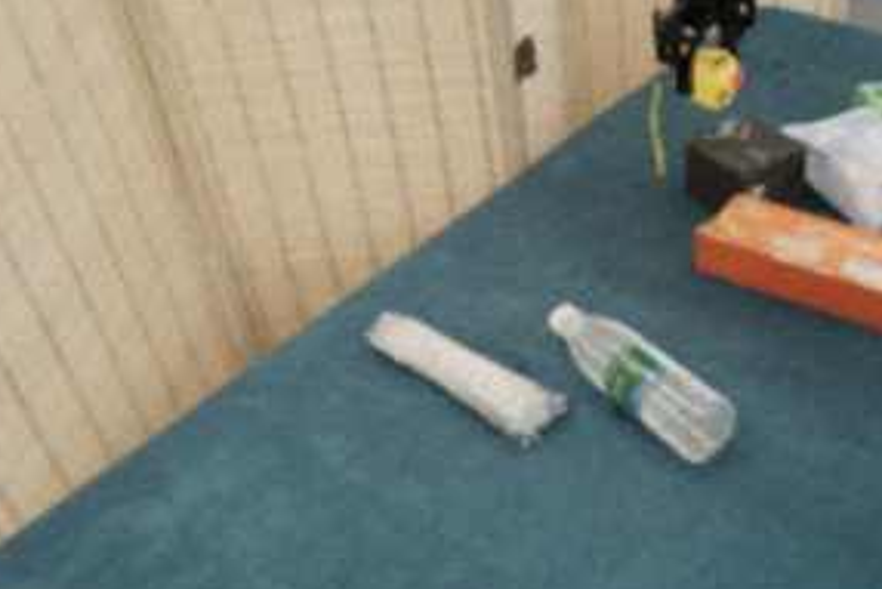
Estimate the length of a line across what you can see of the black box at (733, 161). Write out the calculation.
Real size ≈ 14.3 cm
Edges: (684, 161), (807, 161)
Size in the image = 807 - 684 = 123 px
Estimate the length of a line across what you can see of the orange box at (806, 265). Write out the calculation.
Real size ≈ 9.7 cm
Edges: (795, 301), (821, 219)
Size in the image = sqrt((821 - 795)^2 + (301 - 219)^2) = 86 px
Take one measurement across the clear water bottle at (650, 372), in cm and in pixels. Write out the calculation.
Real size ≈ 6.2 cm
Edges: (623, 406), (666, 354)
Size in the image = sqrt((666 - 623)^2 + (406 - 354)^2) = 67 px
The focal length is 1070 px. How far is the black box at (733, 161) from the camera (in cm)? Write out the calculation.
Depth = focal length * real size / size in the image = 1070 * 14.3 / 123 = 124.4 cm
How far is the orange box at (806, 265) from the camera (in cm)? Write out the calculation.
Depth = focal length * real size / size in the image = 1070 * 9.7 / 86 = 120.7 cm
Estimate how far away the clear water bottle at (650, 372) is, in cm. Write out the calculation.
Depth = focal length * real size / size in the image = 1070 * 6.2 / 67 = 99.0 cm
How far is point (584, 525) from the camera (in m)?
0.93
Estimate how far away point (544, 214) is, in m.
1.30
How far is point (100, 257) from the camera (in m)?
1.17
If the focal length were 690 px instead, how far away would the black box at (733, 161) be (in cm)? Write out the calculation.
Depth = focal length * real size / size in the image = 690 * 14.3 / 123 = 80.2 cm
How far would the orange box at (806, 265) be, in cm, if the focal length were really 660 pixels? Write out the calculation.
Depth = focal length * real size / size in the image = 660 * 9.7 / 86 = 74.4 cm
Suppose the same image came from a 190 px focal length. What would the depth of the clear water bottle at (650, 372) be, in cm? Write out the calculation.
Depth = focal length * real size / size in the image = 190 * 6.2 / 67 = 17.6 cm
